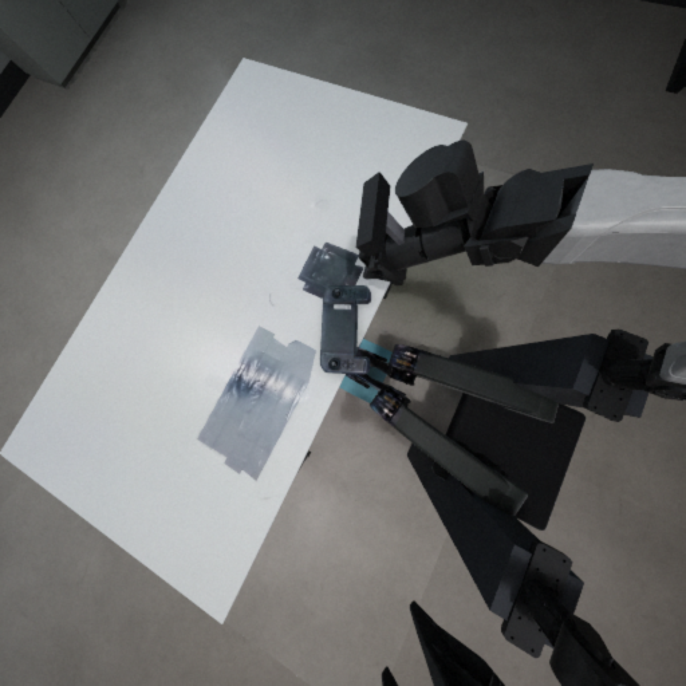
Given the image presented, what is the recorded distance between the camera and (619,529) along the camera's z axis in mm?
1026

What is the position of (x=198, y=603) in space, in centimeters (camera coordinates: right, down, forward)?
(-33.1, 60.0, 46.0)

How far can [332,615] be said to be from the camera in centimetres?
108.7

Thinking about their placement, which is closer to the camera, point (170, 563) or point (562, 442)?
point (170, 563)

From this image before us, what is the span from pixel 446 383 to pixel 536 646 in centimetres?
53.8

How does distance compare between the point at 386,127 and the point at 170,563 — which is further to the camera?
the point at 386,127

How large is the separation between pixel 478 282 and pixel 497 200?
1261 mm

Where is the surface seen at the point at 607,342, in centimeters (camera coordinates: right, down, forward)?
(60.6, -0.2, 45.8)

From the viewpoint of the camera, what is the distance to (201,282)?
0.567 meters

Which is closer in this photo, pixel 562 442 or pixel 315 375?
pixel 315 375

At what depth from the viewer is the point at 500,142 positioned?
4.458 feet

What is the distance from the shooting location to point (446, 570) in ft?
3.507

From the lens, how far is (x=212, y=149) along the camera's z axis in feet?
2.046

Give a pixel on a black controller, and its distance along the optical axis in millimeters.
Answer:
[339,310], 507 millimeters

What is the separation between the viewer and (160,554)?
1.580ft

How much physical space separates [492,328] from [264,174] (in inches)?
53.34

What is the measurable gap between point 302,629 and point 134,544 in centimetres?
125.9

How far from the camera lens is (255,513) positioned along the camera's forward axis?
47.5 cm
